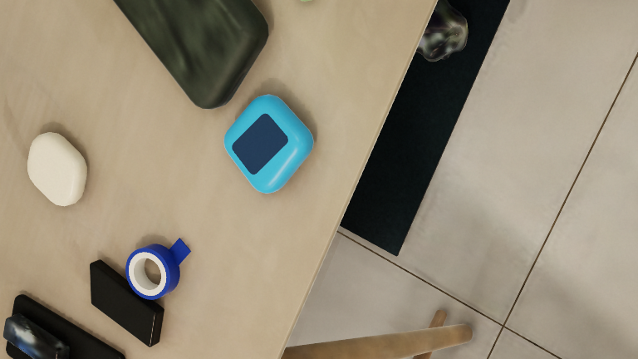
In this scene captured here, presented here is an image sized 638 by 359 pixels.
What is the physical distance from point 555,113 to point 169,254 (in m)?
0.77

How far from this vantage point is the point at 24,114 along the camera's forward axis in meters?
1.14

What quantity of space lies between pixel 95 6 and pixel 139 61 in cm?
6.7

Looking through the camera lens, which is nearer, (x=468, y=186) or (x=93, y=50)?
(x=93, y=50)

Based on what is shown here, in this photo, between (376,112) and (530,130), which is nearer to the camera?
(376,112)

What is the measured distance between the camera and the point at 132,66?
1.07 m

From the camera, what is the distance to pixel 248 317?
1.06 m

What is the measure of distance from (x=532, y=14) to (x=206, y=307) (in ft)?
2.58

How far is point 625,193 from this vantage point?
164.5cm

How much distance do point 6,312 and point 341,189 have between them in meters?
0.41

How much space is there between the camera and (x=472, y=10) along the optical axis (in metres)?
1.68

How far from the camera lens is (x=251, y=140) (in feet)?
3.27

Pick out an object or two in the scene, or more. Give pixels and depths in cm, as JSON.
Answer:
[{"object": "black rectangular block", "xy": [125, 313], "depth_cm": 110.7}, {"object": "cream rounded block", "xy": [59, 157], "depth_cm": 110.2}, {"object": "light blue gadget", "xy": [266, 130], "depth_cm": 98.9}]

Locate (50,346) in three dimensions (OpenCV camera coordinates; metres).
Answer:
(-0.264, 0.165, 1.141)

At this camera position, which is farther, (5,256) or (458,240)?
(458,240)

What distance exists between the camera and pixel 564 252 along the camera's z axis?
170.1cm

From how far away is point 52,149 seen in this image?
1103 mm

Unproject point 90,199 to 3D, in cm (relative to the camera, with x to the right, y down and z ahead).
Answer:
(-22.0, 2.0, 112.0)
